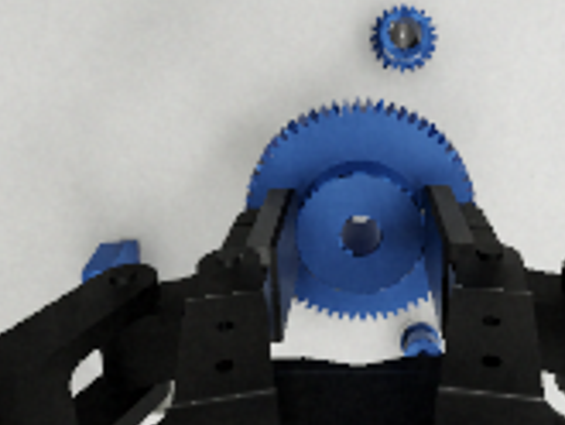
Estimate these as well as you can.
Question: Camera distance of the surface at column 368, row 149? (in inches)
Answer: 6.1 inches.

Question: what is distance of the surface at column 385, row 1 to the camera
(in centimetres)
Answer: 19.4 centimetres.

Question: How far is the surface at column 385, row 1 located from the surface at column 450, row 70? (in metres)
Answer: 0.032 metres.

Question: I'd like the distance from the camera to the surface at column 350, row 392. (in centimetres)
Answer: 8.4 centimetres.

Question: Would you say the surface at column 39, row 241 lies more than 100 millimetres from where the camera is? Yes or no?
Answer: Yes.

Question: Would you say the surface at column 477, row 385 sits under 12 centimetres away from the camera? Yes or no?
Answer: Yes.

